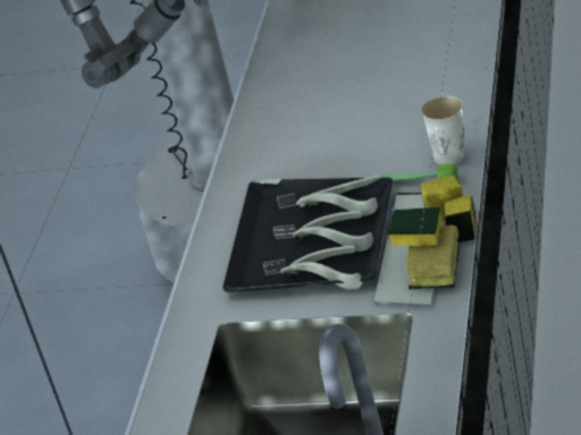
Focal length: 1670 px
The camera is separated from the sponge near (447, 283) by 3.12 m.
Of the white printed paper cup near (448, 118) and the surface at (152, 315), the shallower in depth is the white printed paper cup near (448, 118).
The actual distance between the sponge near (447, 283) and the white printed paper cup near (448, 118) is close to 0.41 m.
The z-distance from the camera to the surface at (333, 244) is 3.31 m.
